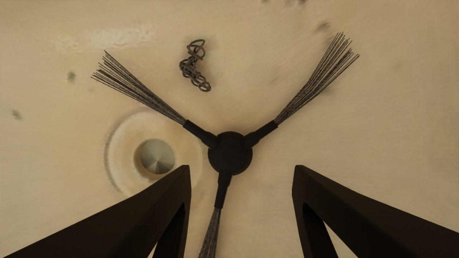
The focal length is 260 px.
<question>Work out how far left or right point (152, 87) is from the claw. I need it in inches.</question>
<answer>About 2.1 in to the left, I think.</answer>
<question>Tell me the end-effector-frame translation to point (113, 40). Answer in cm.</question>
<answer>In the gripper's frame, the offset from the fingertips to point (113, 40) is 7.1 cm to the left, 4.3 cm up and 7.1 cm forward.</answer>
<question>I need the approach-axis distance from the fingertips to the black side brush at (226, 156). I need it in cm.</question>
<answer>Something like 3.8 cm.</answer>
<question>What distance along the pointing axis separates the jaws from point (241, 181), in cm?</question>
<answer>Roughly 5.0 cm.</answer>
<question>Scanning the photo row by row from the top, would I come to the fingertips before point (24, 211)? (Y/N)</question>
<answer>Y.</answer>
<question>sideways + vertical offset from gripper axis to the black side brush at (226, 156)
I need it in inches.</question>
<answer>The gripper should go 0.3 in to the left and 0.6 in down.</answer>
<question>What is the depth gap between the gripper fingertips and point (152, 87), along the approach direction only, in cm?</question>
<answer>Point (152, 87) is 7.1 cm ahead.</answer>
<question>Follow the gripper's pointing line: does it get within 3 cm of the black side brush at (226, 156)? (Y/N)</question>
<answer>Y.</answer>
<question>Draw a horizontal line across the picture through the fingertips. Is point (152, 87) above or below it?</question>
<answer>Point (152, 87) appears above the fingertips in the picture.</answer>
